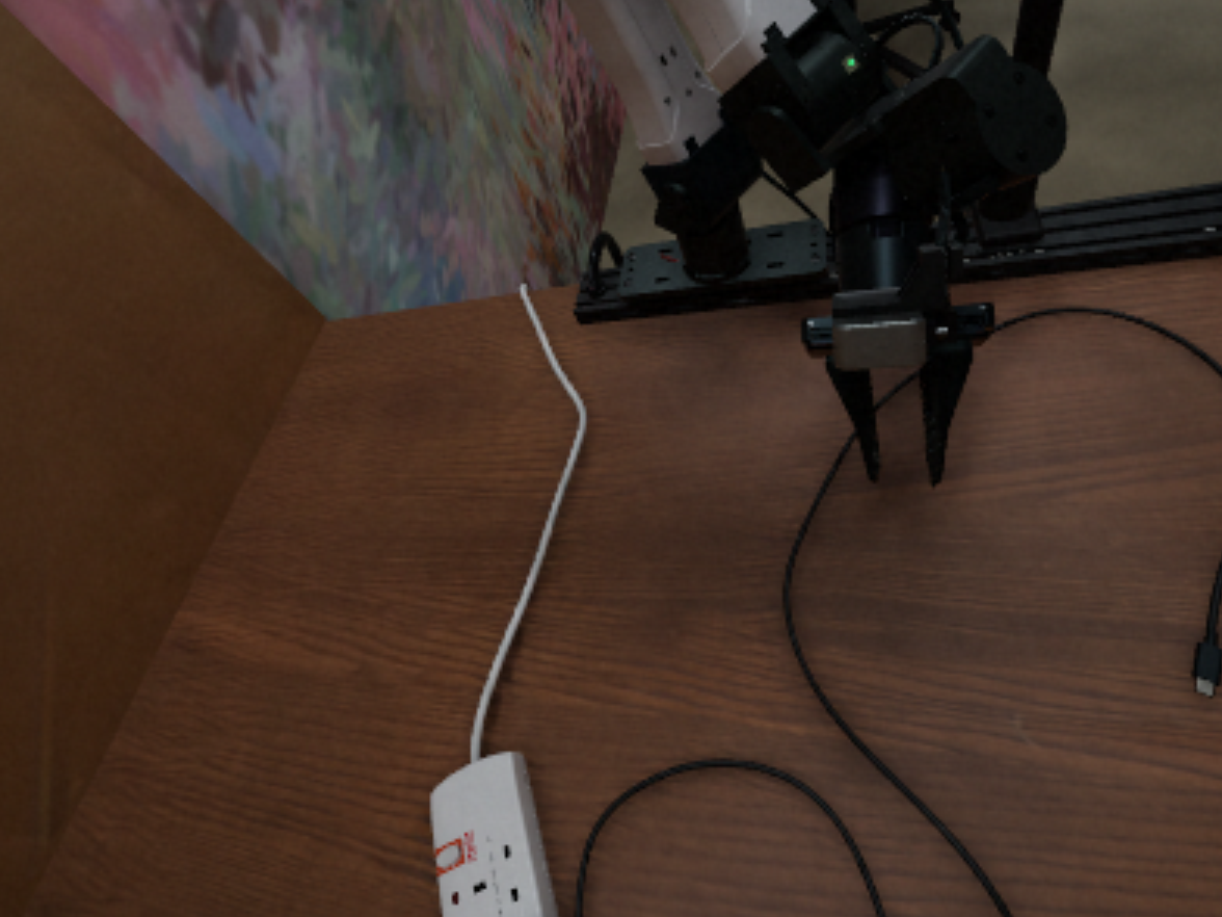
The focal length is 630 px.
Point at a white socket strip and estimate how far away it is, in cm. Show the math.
Position in the image: (490, 843)
Edges: (436, 871), (542, 848)
Span in the image = √((542 − 436)² + (871 − 848)²) = 108 px
Physical span ≈ 7.2 cm
Depth = focal length × physical span / span in the image = 630 × 7.2 / 108 = 42.0 cm
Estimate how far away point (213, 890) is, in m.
0.477
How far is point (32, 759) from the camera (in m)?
0.533
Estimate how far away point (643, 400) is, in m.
0.604
